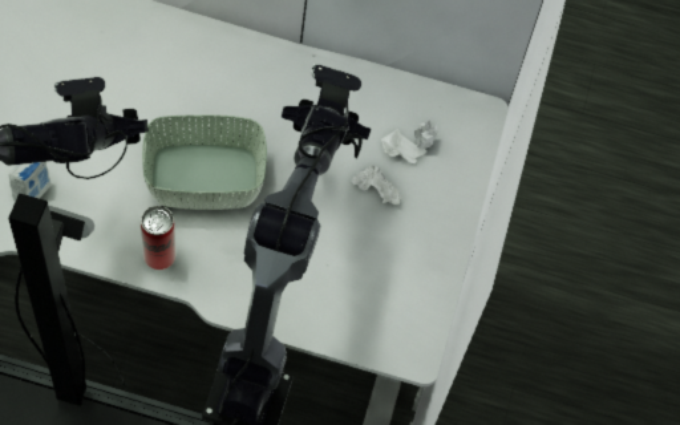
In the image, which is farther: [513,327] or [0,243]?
[513,327]

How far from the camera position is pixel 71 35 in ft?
9.176

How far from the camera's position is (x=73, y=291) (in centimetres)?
336.9

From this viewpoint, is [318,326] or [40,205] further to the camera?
[318,326]

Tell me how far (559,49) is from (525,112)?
68.72 inches

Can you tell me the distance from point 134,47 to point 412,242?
2.103 ft

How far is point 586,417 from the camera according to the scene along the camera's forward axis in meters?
3.331

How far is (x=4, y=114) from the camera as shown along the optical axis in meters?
2.710

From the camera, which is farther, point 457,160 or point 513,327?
point 513,327

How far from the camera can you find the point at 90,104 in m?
2.320

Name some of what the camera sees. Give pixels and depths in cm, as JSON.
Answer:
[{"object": "white crumpled tissue", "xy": [425, 134], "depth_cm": 270.1}, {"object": "soda can", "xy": [160, 255], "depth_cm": 253.7}, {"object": "green basket", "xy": [187, 183], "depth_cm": 267.4}]

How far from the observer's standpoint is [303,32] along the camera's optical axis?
2791 millimetres

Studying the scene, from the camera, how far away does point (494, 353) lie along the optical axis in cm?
338.2

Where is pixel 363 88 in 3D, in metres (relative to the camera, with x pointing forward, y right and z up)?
(2.795, 0.043, 0.232)

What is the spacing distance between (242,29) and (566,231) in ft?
3.541

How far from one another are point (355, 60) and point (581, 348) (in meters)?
0.982

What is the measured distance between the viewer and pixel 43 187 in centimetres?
262.2

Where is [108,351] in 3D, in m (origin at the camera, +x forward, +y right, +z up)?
(3.313, -0.513, -0.307)
